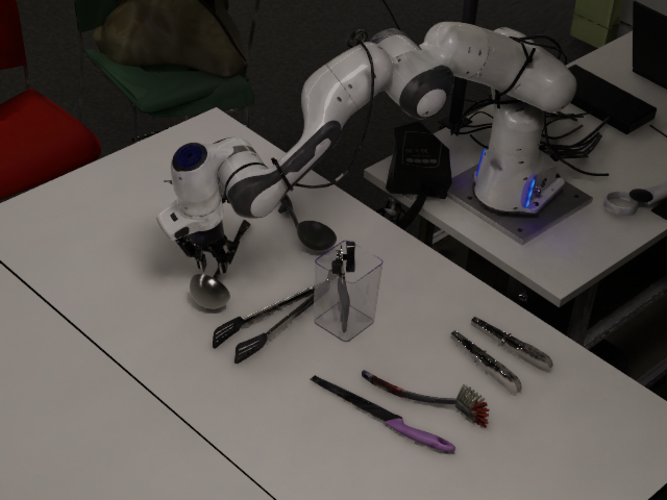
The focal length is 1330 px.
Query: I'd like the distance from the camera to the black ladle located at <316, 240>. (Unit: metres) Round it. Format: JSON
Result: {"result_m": 2.9}
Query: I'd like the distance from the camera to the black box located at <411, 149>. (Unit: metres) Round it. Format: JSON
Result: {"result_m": 3.1}
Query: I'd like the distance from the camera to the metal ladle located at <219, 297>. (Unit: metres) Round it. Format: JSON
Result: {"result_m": 2.7}
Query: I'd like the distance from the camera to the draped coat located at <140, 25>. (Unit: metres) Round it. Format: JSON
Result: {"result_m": 4.0}
